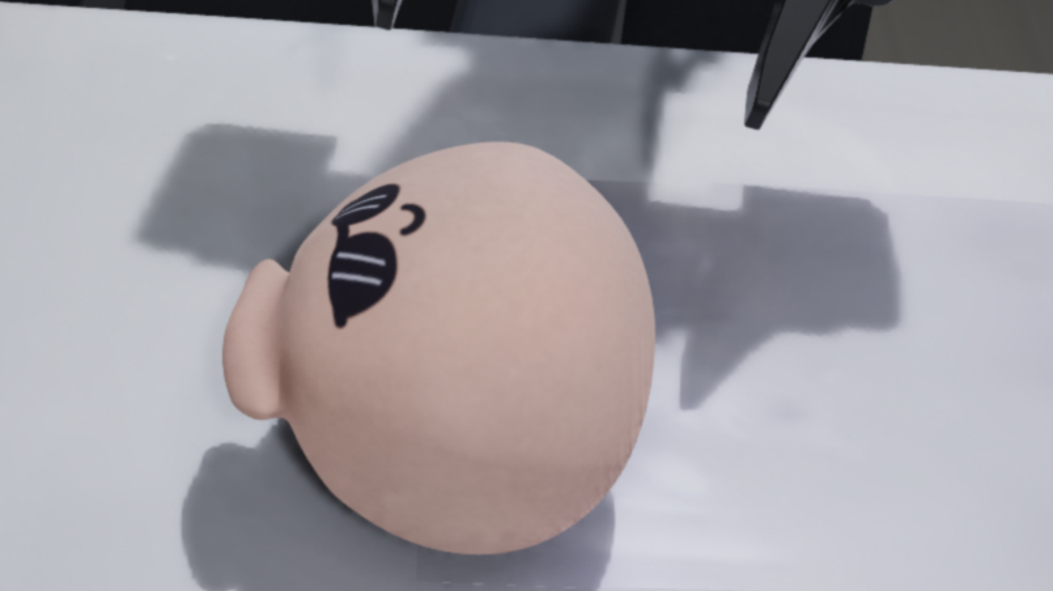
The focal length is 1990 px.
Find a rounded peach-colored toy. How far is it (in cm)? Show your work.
Location: (493, 347)
Endpoints: (332, 492), (597, 192)
Size in the image = √((597 - 332)² + (492 - 192)²) = 400 px
Actual size ≈ 8.3 cm
Distance from the camera = focal length × actual size / size in the image = 1990 × 8.3 / 400 = 41.3 cm
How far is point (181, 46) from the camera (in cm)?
59.3
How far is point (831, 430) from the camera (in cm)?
48.2
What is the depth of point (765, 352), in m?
0.504
